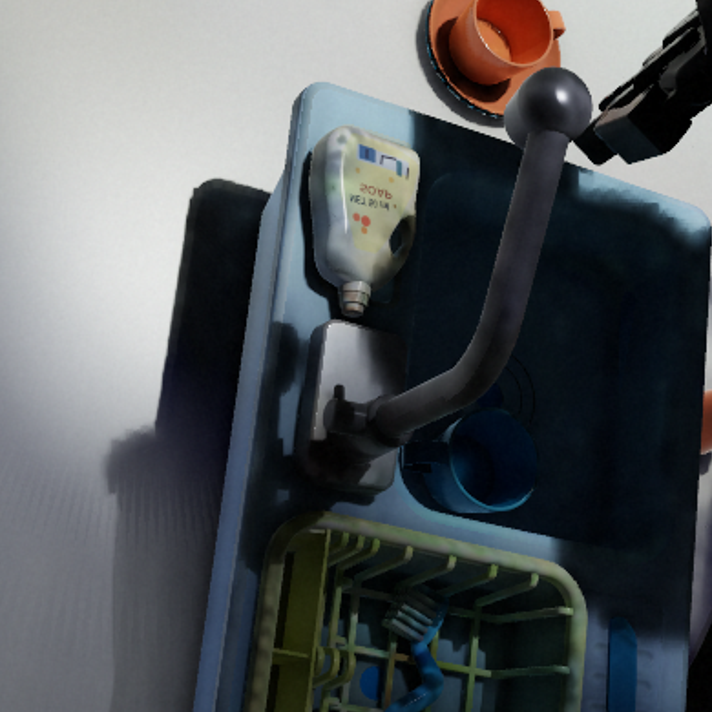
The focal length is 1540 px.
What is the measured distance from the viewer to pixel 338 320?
0.778 metres

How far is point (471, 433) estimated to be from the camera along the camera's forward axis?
0.875 meters

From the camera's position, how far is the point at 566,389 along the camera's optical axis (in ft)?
3.018

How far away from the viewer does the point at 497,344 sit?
645mm

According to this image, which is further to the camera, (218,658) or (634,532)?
(634,532)

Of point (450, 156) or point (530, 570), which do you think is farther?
point (450, 156)

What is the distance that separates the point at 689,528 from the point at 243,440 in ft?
0.838

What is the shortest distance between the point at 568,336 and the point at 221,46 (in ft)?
0.881

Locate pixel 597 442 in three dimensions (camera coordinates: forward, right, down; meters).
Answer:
(0.918, 0.144, 0.052)

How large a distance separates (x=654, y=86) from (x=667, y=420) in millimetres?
217

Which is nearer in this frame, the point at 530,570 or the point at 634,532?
the point at 530,570

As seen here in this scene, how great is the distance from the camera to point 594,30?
41.43 inches

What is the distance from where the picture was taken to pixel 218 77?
3.001 ft

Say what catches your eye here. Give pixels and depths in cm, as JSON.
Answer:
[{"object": "blue mug", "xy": [493, 479], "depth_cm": 87.8}, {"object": "orange mug", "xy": [513, 35], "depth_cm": 99.7}, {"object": "grey toy faucet", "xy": [353, 373], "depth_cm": 77.4}, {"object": "toy dish brush", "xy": [409, 610], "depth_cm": 81.4}]

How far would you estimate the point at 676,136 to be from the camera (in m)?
0.735

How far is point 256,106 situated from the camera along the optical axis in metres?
0.921

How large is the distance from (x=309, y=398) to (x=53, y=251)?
178mm

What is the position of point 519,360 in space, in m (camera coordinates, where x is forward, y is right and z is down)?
(0.912, 0.097, 0.003)
